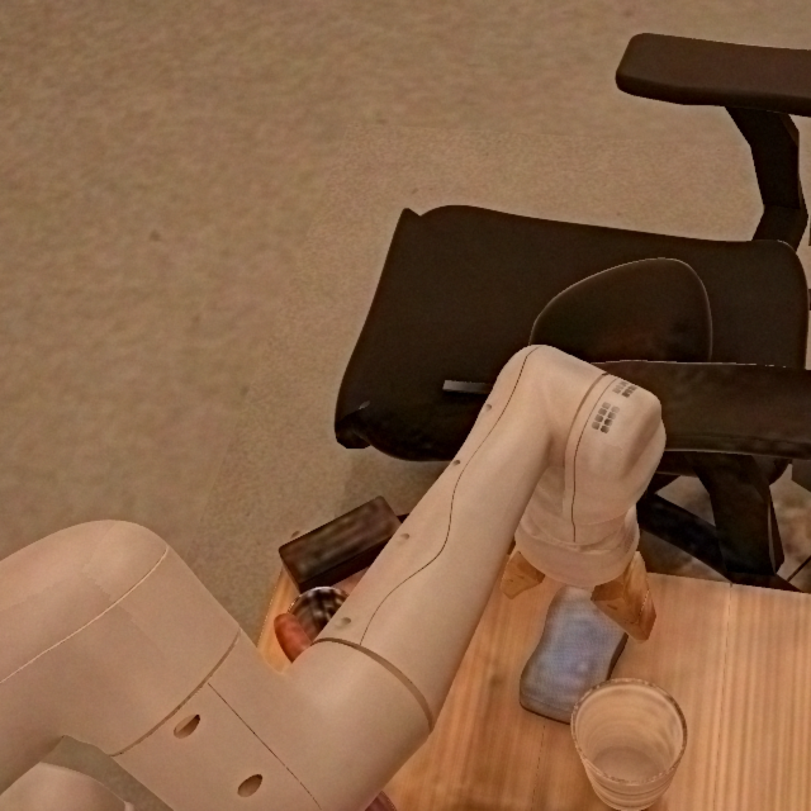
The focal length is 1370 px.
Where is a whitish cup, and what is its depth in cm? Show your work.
Location: (645, 740)
Edges: (609, 680), (657, 799)
Apparent span = √((657 − 609)² + (799 − 680)²) = 128 px
Physical span ≈ 10.5 cm
Distance from the camera = focal length × physical span ÷ apparent span = 1370 × 10.5 ÷ 128 = 112.4 cm
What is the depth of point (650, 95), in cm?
155.5
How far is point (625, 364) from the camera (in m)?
1.293
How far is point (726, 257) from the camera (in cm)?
159.0
